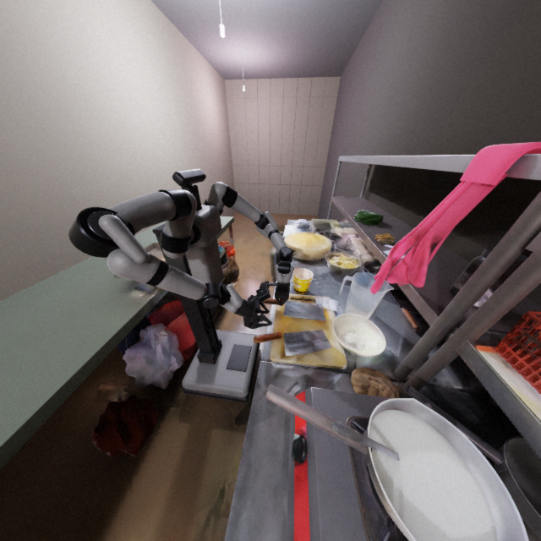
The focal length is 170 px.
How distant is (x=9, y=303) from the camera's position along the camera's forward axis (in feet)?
2.934

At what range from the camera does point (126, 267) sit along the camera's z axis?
0.352 metres

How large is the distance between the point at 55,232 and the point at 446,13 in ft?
9.567

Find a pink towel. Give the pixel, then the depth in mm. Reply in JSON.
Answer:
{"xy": [502, 158], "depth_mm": 345}

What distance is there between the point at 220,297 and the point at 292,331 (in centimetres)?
40.1

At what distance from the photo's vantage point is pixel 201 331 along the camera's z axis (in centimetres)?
111.3

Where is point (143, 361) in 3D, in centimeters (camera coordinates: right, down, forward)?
(-80.5, 57.5, 108.2)

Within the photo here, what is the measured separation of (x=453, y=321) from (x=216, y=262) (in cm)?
88.5

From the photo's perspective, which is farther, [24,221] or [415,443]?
[24,221]

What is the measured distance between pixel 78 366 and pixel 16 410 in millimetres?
147

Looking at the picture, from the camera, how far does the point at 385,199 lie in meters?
1.489

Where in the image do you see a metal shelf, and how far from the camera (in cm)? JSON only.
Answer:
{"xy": [522, 418], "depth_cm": 30.1}

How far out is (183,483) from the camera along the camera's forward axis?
3.061ft

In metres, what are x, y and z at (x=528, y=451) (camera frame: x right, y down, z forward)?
(0.669, 0.470, 0.443)

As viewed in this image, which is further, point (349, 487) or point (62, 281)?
point (62, 281)

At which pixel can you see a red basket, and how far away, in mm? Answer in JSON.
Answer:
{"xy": [530, 368], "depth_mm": 326}

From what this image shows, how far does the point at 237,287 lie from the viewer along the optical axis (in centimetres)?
232.0

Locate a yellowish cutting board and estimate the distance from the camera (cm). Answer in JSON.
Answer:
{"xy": [285, 325], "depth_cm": 79.6}

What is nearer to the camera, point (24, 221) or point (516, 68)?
point (516, 68)

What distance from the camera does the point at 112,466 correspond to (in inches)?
38.60

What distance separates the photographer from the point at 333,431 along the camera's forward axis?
321 mm
